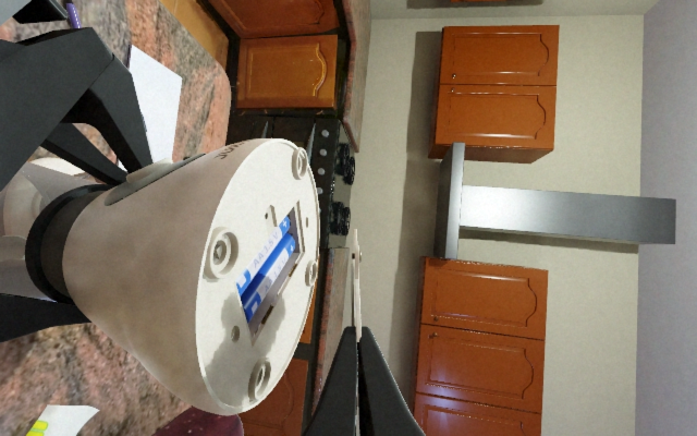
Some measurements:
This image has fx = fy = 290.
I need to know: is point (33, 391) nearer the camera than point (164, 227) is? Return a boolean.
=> false
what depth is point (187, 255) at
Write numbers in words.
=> seven centimetres
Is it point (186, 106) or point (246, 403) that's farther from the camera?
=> point (186, 106)
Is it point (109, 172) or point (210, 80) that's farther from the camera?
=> point (210, 80)
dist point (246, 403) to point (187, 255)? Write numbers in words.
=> seven centimetres
